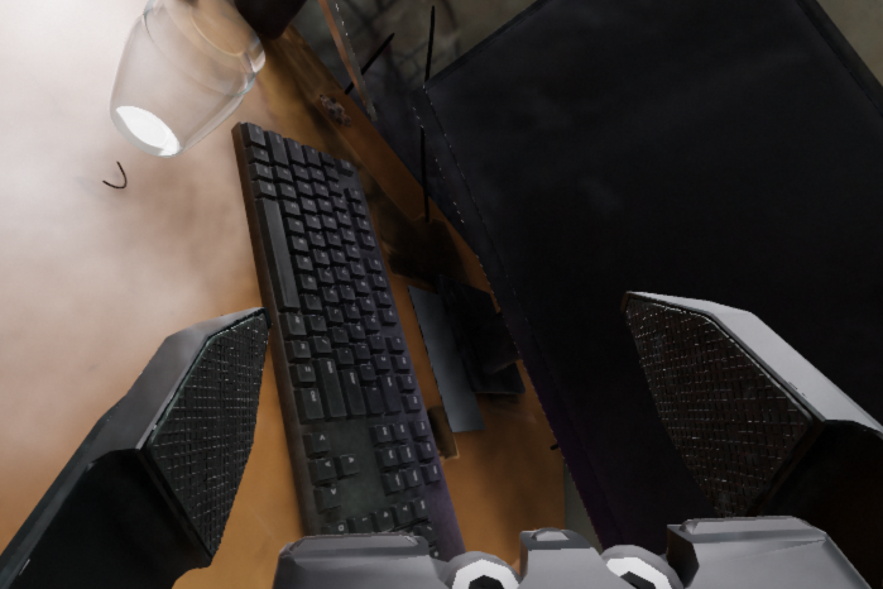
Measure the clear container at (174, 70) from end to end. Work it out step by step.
Physical span ≈ 11.6 cm
Edges: (132, 145), (227, 2)
Apparent span = √((227 − 132)² + (145 − 2)²) = 172 px
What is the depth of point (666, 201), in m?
0.372
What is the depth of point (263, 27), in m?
0.512
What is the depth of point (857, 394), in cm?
31.1
